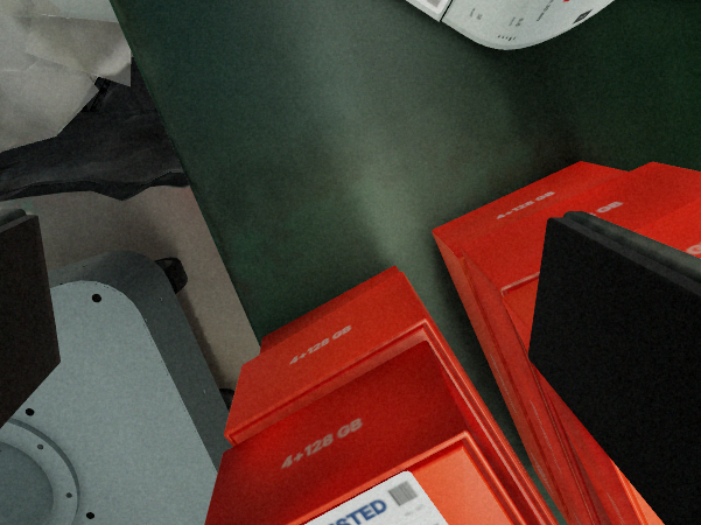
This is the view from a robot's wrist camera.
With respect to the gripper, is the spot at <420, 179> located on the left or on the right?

right

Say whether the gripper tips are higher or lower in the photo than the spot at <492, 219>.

lower

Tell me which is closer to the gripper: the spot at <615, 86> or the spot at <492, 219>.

spot at <492, 219>

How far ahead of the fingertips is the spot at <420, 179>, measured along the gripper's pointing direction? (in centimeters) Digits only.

19.2

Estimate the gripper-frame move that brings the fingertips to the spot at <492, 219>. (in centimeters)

right: 9.5, then down: 2.8, then forward: 16.3

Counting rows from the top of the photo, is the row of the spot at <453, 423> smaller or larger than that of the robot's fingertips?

larger

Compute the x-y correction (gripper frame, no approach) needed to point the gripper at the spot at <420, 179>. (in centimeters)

right: 6.3, then down: 1.2

